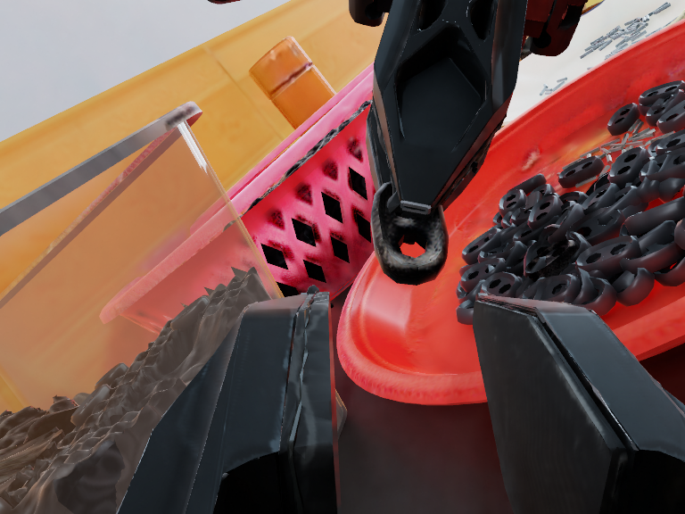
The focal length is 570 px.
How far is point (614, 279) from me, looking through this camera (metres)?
~0.188 meters.

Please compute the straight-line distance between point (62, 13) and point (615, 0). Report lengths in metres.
~0.517 meters.

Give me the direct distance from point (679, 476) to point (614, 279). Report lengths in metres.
~0.155 meters.

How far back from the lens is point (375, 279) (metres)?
~0.293 meters.

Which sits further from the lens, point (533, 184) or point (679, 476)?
Point (533, 184).

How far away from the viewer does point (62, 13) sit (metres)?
~0.582 meters.

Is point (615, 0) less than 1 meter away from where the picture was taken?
Yes.

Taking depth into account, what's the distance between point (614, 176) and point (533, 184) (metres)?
~0.069 meters.

